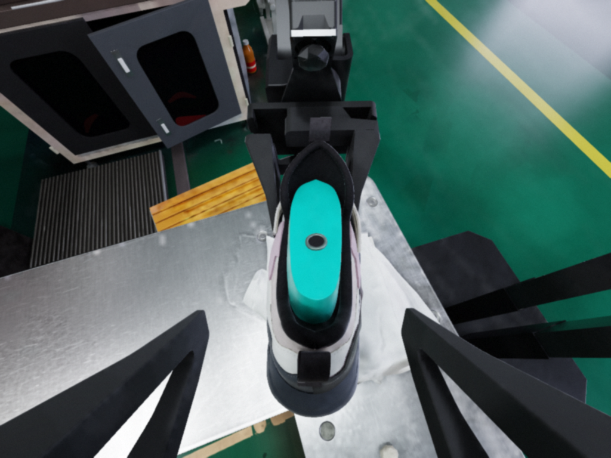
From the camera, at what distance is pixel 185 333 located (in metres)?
0.087

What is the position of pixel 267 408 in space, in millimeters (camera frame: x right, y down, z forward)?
(-46, 219, 319)

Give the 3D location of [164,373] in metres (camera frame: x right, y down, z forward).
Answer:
(-0.040, 0.041, 0.075)

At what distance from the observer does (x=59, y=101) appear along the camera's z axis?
1104 mm

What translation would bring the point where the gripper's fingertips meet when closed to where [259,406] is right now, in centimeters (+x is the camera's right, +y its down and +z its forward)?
(-5.7, 18.0, 21.3)

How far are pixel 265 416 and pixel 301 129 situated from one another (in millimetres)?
327

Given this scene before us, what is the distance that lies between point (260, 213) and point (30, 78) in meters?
1.266

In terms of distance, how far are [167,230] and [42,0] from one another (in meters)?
1.084

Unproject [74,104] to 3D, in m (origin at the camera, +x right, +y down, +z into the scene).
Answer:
(-1.002, -0.542, 1.132)

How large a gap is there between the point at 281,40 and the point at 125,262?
0.379m

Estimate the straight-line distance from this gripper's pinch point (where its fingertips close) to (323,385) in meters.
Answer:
0.093

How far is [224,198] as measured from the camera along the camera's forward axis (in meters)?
0.772

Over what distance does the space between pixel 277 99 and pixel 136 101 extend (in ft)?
3.834

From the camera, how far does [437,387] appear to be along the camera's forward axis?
0.287ft

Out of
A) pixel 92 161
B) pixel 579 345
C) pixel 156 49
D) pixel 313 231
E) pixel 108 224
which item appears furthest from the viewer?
pixel 92 161

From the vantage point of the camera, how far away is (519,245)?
124.5 cm

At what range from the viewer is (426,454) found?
0.977ft

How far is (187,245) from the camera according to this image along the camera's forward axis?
0.414 m

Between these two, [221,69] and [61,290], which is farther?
[221,69]

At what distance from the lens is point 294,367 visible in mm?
160

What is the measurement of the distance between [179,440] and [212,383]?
28.9 centimetres

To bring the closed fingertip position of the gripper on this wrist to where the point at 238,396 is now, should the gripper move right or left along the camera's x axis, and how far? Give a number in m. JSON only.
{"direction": "left", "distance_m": 0.083}

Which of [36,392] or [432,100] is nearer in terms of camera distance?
[36,392]

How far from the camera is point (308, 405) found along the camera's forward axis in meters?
0.178

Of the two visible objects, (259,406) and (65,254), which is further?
(65,254)

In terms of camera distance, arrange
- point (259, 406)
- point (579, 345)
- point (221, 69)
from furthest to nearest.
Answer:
point (221, 69) > point (579, 345) > point (259, 406)

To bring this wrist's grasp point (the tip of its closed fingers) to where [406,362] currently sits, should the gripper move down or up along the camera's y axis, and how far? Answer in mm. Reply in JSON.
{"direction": "down", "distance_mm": 128}
